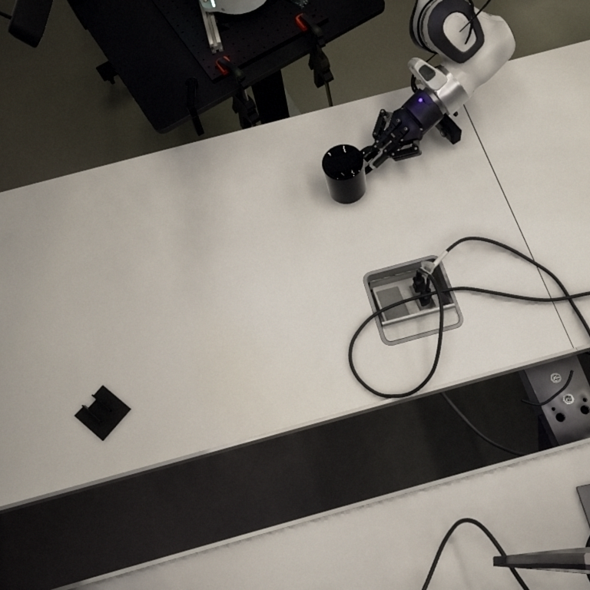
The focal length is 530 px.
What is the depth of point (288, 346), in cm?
102.1
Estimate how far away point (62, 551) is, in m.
1.604
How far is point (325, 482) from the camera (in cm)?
162.3
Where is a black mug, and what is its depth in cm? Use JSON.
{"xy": [344, 176], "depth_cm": 103.8}
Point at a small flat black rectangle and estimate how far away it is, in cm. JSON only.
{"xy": [104, 417], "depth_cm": 99.3}
